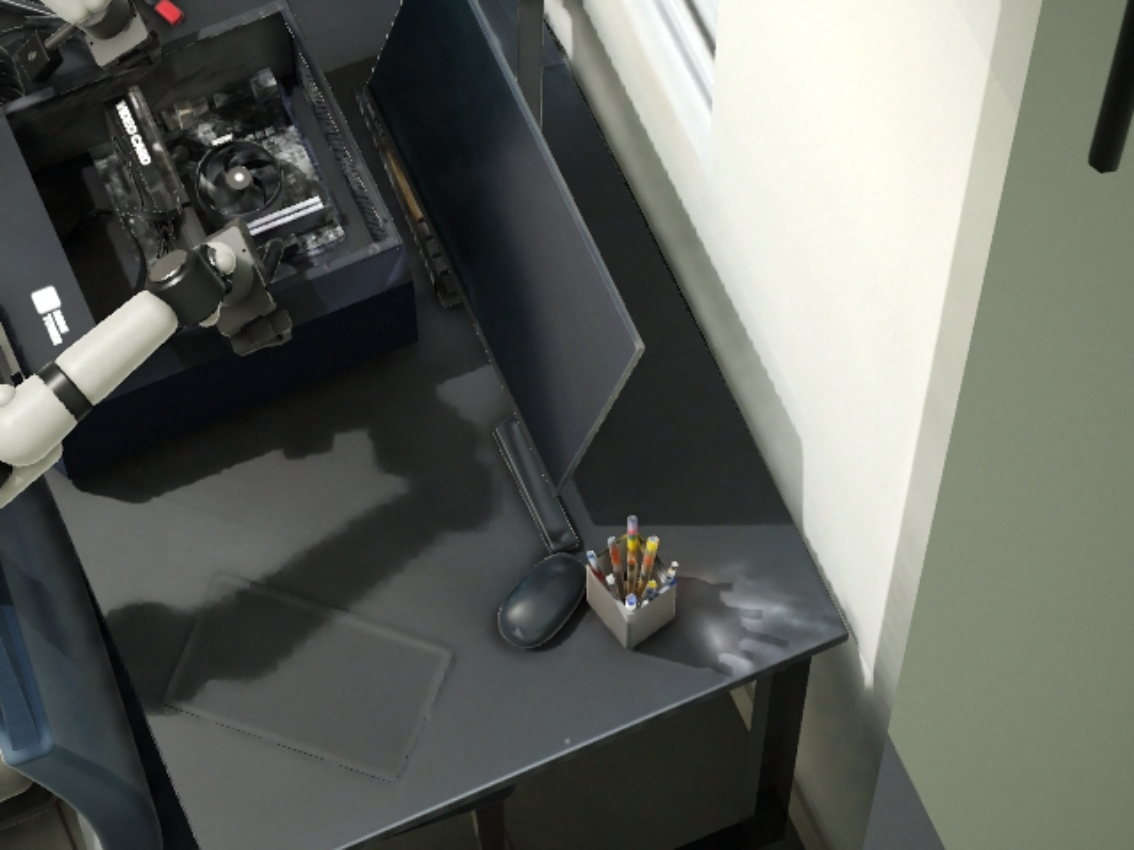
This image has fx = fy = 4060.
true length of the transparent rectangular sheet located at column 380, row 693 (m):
0.27
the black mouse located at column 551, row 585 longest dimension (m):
0.12
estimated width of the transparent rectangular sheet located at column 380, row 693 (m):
0.17
